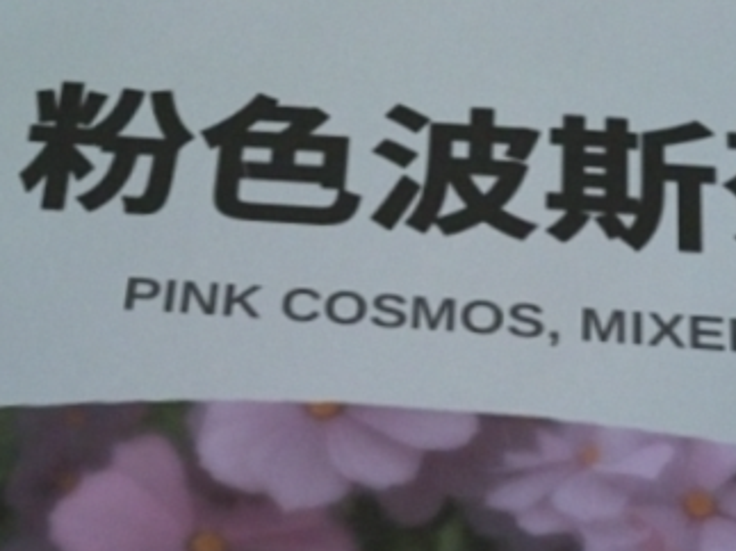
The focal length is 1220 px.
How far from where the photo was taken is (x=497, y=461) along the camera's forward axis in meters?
0.081

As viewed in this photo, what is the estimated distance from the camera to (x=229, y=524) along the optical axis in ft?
0.262

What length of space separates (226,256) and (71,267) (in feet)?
0.036

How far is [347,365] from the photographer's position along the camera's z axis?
0.084 metres

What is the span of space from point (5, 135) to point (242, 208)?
19mm

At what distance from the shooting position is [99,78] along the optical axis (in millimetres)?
94

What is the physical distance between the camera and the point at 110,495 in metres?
0.081

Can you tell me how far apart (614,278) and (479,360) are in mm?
11

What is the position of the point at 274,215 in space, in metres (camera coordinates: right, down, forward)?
(-0.007, -0.004, 0.089)

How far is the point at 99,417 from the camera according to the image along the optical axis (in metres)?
0.083

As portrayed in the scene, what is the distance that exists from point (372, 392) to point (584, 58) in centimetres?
3.1

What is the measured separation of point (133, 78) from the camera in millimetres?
94

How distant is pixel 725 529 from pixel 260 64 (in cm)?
4.8

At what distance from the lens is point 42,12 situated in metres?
0.096

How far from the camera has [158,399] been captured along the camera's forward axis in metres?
0.084

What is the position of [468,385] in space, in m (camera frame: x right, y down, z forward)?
(0.007, 0.008, 0.083)

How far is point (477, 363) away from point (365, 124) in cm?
2.0

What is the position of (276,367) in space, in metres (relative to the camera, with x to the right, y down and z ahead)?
(-0.006, 0.006, 0.084)
